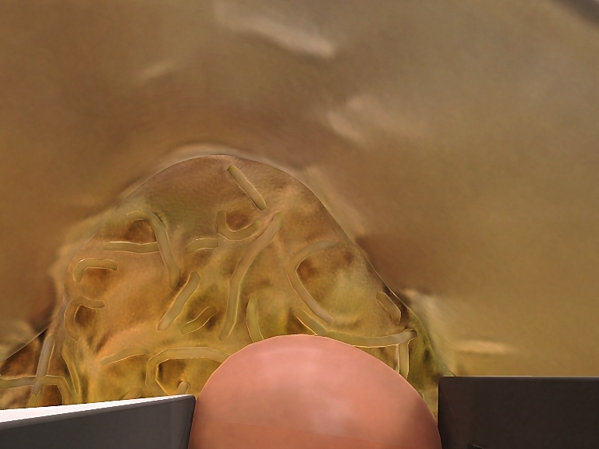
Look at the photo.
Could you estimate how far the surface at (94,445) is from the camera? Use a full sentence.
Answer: In camera coordinates, the surface at (94,445) has a depth of 1.8 in.
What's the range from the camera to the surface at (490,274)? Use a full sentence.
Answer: Seen from the camera, the surface at (490,274) lies at a depth of 4.4 in.
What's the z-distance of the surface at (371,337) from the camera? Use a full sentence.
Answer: The camera sees the surface at (371,337) at a depth of 5.8 in.
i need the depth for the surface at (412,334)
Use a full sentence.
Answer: The camera is separated from the surface at (412,334) by 6.0 in.
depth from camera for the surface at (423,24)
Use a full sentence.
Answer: The camera sees the surface at (423,24) at a depth of 3.2 in.
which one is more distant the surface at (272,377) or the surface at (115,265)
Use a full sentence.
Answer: Of the surface at (272,377) and the surface at (115,265), the camera is farther from the surface at (115,265).
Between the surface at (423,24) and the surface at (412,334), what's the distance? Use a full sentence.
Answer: The surface at (412,334) lies at a distance from the surface at (423,24) of about 4.1 in.
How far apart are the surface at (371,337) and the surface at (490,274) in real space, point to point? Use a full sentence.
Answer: A straight line from the surface at (371,337) to the surface at (490,274) would be 2.0 in long.
